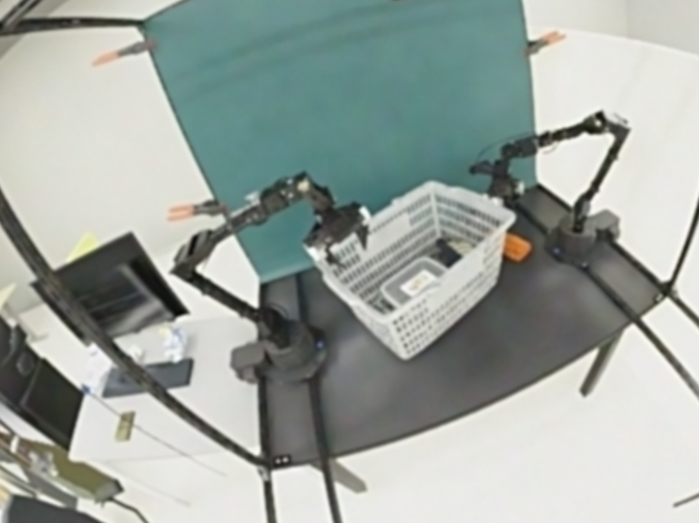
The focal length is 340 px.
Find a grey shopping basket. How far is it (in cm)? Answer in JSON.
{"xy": [461, 277], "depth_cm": 78.7}
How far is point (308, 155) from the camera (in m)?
1.061
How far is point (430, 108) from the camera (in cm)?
107.0
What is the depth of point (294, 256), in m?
1.228
